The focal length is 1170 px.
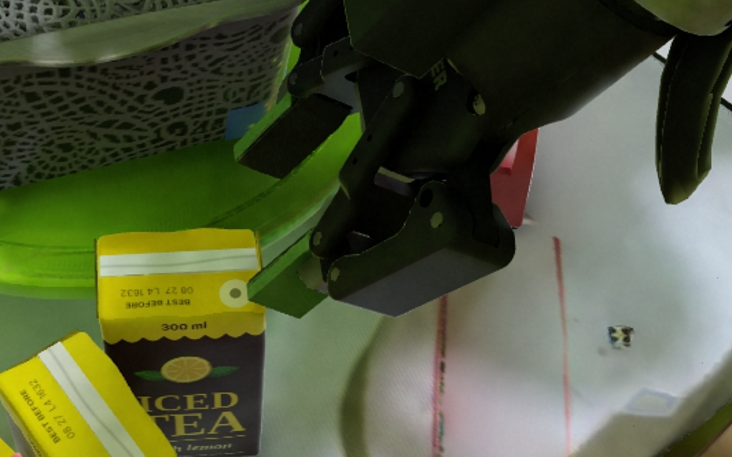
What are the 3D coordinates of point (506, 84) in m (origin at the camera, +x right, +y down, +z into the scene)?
(0.040, -0.041, 0.337)

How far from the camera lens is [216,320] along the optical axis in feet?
1.438

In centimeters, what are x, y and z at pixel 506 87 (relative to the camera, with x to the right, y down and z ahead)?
(4.0, -4.0, 33.8)

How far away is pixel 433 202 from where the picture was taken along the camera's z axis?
346 mm

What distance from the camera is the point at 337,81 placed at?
41.1cm

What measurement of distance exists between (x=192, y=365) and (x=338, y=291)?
0.373ft

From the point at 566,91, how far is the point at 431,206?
5.1 cm

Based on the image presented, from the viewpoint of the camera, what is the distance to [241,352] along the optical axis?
17.98 inches

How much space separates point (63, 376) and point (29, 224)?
0.413 ft

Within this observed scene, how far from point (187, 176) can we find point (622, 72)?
0.832ft

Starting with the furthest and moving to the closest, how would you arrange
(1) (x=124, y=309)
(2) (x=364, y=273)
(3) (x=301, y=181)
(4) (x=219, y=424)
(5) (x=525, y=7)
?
(3) (x=301, y=181) > (4) (x=219, y=424) > (1) (x=124, y=309) > (2) (x=364, y=273) > (5) (x=525, y=7)

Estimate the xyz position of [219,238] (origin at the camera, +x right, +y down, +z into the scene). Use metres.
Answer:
(-0.057, 0.004, 0.454)

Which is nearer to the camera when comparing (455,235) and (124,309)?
(455,235)

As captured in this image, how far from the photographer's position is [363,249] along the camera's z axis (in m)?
0.387

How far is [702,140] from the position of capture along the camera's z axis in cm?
37.2

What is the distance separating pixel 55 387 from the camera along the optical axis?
41.0cm

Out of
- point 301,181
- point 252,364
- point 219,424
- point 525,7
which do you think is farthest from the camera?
point 301,181

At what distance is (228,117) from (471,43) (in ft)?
0.706

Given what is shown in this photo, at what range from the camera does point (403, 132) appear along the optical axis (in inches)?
14.62

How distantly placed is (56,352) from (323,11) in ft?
0.512

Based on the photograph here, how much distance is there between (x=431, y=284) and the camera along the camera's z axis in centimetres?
36.3

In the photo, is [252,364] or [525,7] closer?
[525,7]

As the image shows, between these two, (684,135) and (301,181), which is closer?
(684,135)
